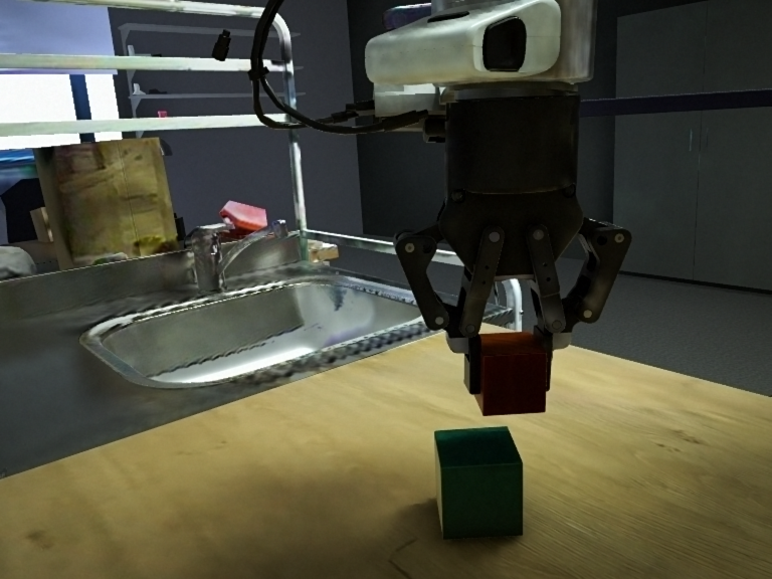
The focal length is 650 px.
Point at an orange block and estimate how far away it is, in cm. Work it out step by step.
Pixel: (524, 394)
Edge pixels: (510, 332), (510, 413)
Size in pixels = 413 - 332 = 81 px
Real size: about 5.3 cm
Distance from the camera = focal length * real size / size in pixels = 650 * 5.3 / 81 = 42.5 cm
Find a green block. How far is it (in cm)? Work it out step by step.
Pixel: (484, 466)
Edge pixels: (476, 428), (482, 537)
Size in pixels = sqrt((482 - 476)^2 + (537 - 428)^2) = 109 px
Real size: about 6.9 cm
Distance from the camera = focal length * real size / size in pixels = 650 * 6.9 / 109 = 41.1 cm
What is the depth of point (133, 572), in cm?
39.1
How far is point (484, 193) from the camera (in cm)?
35.1
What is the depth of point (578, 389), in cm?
61.2
